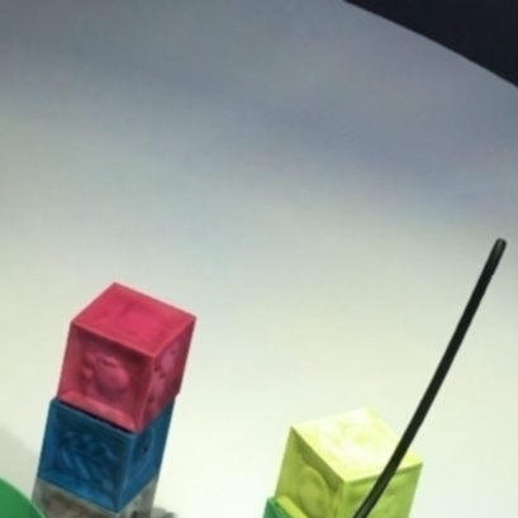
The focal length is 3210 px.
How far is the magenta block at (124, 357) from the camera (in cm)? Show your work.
Physical size ~ 7.5 cm
Edge pixels: (99, 417), (150, 296)
Size in the image = sqrt((150 - 99)**2 + (417 - 296)**2) = 131 px
Distance = focal length * physical size / size in the image = 3210 * 7.5 / 131 = 183.8 cm
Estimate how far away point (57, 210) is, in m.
2.189
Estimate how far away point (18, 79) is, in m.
2.330
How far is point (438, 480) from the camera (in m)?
2.017
